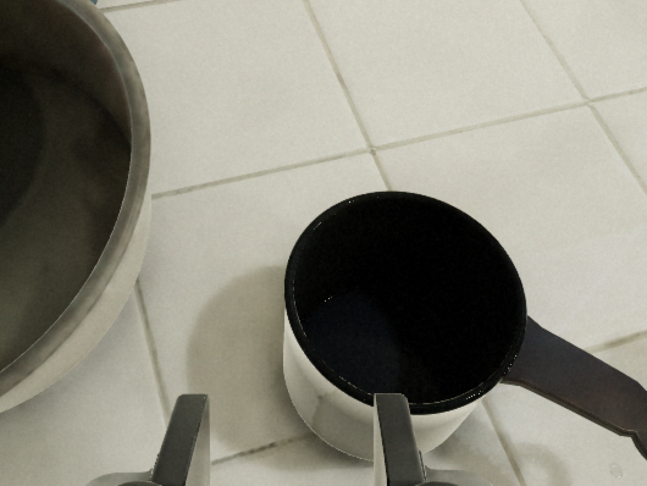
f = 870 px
**Which of the black measuring cup seen at (453, 296) and pixel (365, 11) is closer to the fingertips of the robot arm?
[A] the black measuring cup seen at (453, 296)
[B] pixel (365, 11)**
[A]

**How far is the fingertip position from pixel (556, 145)?
[A] 24.6 cm
[B] 36.7 cm
[C] 55.0 cm**
[A]

